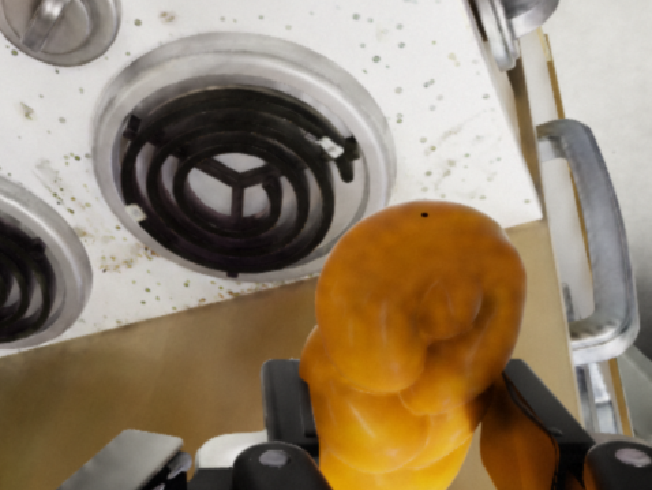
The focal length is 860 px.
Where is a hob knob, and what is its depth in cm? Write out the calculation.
Location: (36, 3)
Opposite edges: (4, 12), (92, 12)
Apparent span = 92 - 4 = 88 px
Actual span ≈ 3.5 cm
Distance from the camera = focal length · actual span / apparent span = 860 · 3.5 / 88 = 34.2 cm
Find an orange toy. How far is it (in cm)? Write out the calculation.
Location: (398, 367)
Opposite edges: (311, 332), (496, 379)
Apparent span = √((496 - 311)² + (379 - 332)²) = 191 px
Actual span ≈ 3.2 cm
Distance from the camera = focal length · actual span / apparent span = 860 · 3.2 / 191 = 14.4 cm
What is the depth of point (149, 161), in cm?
38.6
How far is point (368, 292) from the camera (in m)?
0.133
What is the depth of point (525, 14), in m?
0.350
